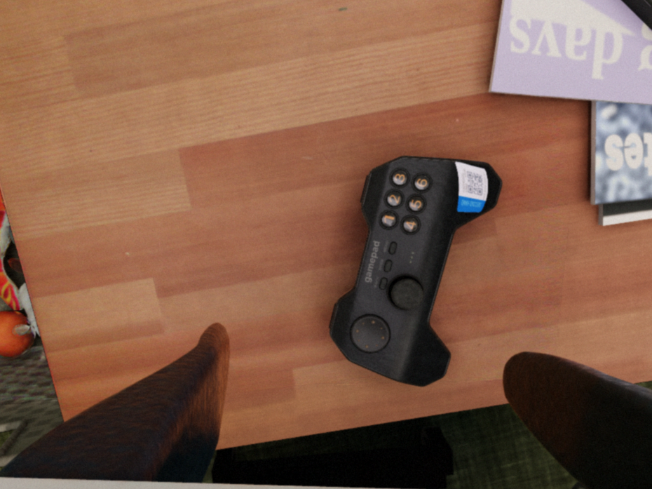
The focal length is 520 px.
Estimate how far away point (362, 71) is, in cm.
35.4
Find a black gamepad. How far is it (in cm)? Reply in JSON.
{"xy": [421, 230], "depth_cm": 32.8}
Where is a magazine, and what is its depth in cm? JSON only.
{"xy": [535, 41], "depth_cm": 33.3}
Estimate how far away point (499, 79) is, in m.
0.337
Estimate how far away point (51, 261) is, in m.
0.380
